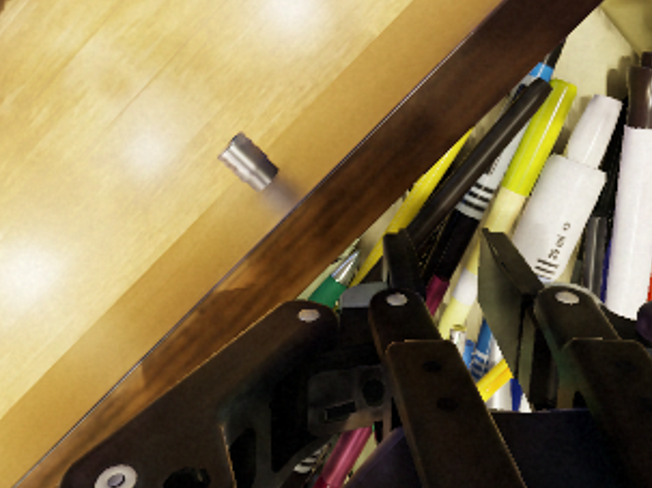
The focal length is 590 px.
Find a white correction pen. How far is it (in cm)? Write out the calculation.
Location: (560, 179)
Edges: (540, 172), (597, 199)
Size in the image = sqrt((597 - 540)^2 + (199 - 172)^2) = 63 px
True size: about 2.4 cm
Depth = focal length * true size / size in the image = 590 * 2.4 / 63 = 22.5 cm
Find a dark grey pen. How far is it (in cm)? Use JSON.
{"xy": [594, 259], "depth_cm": 25.0}
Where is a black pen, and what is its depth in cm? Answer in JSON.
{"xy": [541, 87], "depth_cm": 22.8}
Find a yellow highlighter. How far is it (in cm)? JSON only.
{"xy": [547, 119], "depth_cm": 23.9}
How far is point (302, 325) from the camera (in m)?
0.112
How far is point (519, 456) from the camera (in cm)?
8.3
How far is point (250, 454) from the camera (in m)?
0.100
